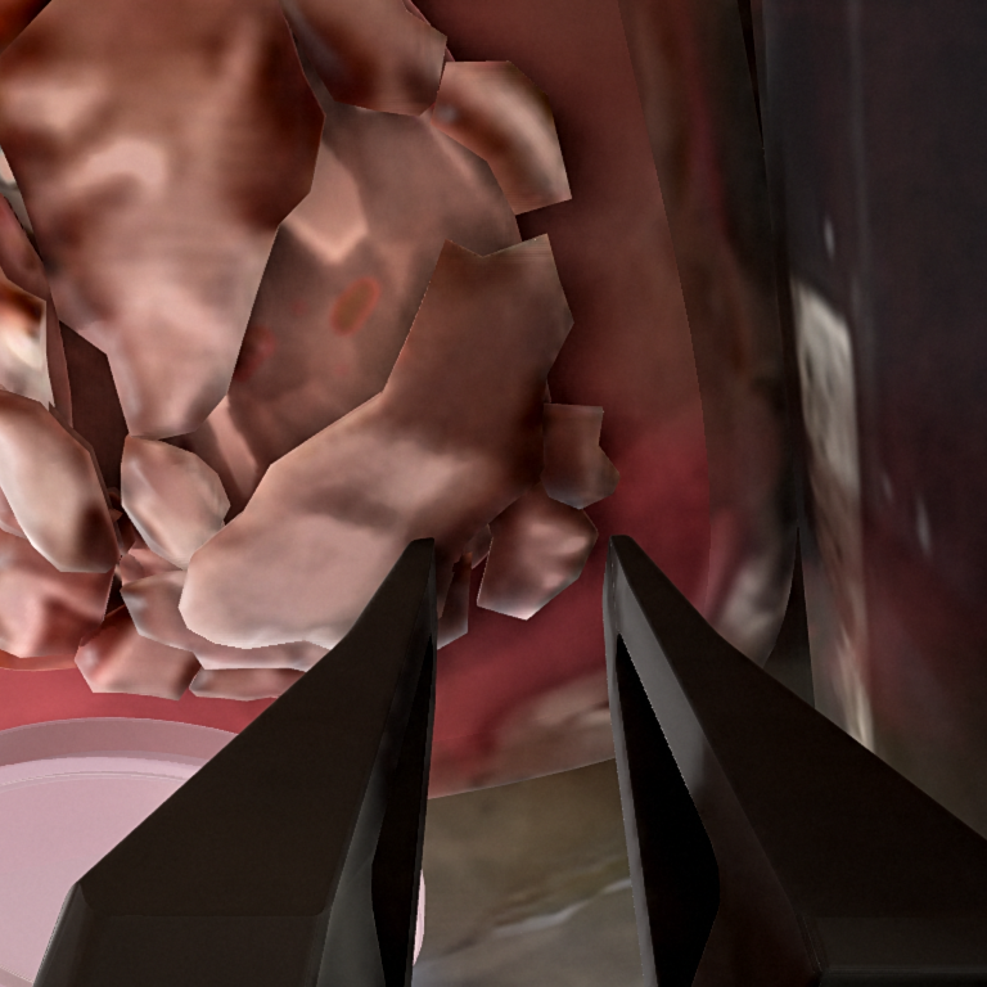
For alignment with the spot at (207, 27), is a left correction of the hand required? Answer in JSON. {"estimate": true}
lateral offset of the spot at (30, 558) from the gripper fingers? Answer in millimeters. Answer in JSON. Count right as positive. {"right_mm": -79}
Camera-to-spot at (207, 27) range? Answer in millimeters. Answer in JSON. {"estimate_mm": 100}
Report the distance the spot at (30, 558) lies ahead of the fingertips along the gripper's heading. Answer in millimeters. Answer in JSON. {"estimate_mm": 5}
